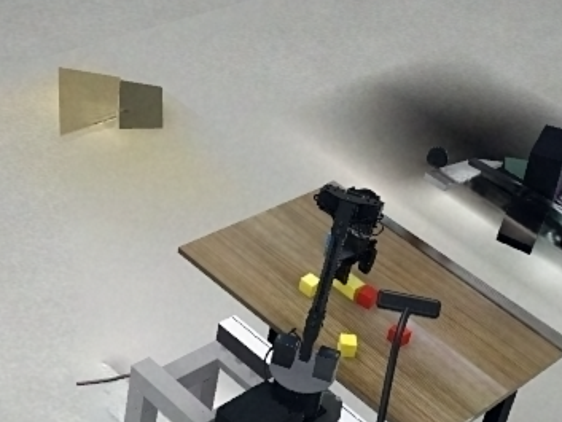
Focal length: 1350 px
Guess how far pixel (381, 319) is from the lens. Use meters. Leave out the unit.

2.49

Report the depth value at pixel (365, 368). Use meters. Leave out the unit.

2.37

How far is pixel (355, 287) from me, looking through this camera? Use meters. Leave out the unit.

2.50

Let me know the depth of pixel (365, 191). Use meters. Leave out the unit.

2.34

